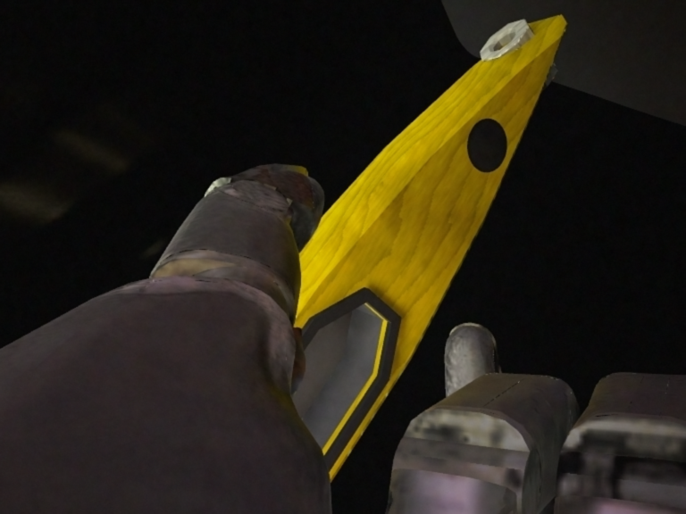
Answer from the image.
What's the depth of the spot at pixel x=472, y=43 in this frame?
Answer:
624 mm
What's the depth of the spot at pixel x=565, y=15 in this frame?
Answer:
454 mm
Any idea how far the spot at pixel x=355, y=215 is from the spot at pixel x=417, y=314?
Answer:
33 mm
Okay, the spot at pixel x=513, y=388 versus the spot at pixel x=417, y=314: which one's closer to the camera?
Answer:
The spot at pixel x=513, y=388
